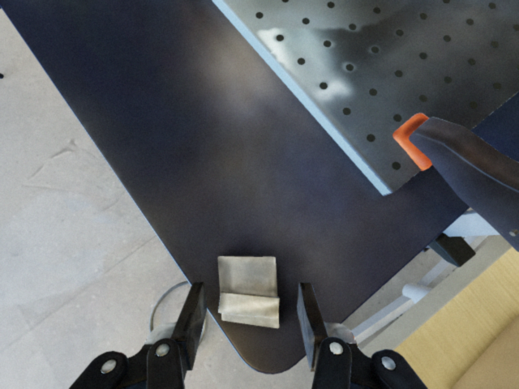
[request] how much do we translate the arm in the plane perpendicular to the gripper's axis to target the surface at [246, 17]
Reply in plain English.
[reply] 0.2 inches left and 6.7 inches up in the end effector's frame.
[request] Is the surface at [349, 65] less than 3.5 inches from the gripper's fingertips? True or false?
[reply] false
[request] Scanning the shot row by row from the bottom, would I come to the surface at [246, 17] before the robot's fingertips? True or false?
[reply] False.
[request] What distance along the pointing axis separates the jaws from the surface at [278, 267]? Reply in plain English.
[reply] 0.7 inches from the fingertips.
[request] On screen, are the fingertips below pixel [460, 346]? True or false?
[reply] False.
